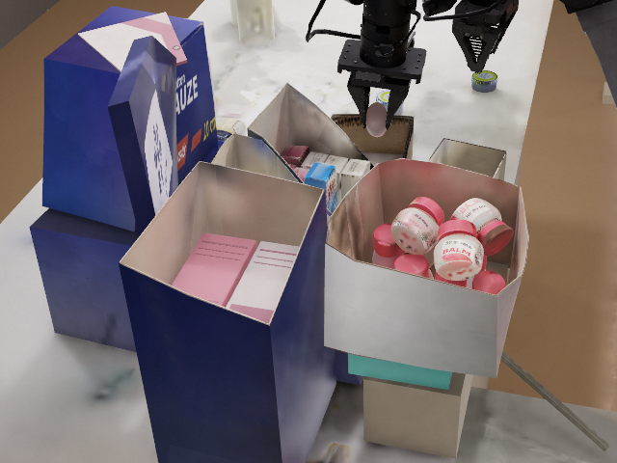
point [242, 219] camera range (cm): 84.2
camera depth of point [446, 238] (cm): 80.7
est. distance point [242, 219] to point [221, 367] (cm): 15.8
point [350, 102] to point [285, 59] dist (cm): 18.2
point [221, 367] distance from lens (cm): 73.6
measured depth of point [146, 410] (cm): 93.2
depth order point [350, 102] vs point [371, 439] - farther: point [350, 102]
